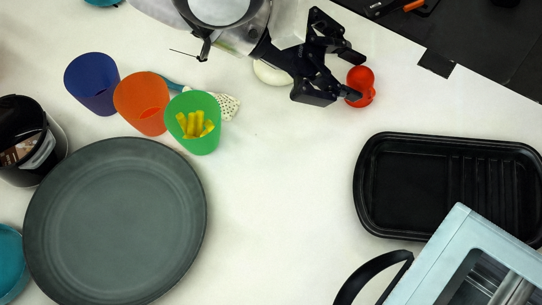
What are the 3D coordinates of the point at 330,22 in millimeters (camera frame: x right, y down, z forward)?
(82, -179, 847)

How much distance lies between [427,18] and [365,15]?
0.105 meters

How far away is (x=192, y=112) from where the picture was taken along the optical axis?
866 millimetres

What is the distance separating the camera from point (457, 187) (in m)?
0.832

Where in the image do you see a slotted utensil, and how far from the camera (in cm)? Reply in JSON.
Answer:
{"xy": [229, 119], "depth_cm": 90.6}

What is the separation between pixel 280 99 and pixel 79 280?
0.380 meters

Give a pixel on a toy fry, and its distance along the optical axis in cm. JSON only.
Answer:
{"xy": [190, 126], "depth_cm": 86.4}

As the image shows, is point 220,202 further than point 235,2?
Yes

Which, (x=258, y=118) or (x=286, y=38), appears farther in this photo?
(x=258, y=118)

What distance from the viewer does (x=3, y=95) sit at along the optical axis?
95.9 centimetres

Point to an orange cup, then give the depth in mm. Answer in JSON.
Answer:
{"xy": [147, 91], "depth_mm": 897}

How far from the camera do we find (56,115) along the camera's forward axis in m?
0.935

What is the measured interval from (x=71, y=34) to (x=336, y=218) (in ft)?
1.735

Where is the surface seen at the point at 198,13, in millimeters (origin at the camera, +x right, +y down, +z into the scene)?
(-73, -140, 618)

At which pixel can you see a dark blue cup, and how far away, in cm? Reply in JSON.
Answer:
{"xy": [95, 87], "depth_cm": 93.5}

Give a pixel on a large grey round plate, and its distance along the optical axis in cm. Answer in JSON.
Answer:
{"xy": [150, 206], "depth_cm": 84.9}

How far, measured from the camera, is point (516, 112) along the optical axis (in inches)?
34.55

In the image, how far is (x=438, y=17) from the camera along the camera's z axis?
0.993 m

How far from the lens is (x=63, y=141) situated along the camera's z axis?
0.872 metres

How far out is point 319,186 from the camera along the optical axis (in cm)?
85.1

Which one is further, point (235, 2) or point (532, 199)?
point (532, 199)

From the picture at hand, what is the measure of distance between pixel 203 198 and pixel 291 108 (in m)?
0.196
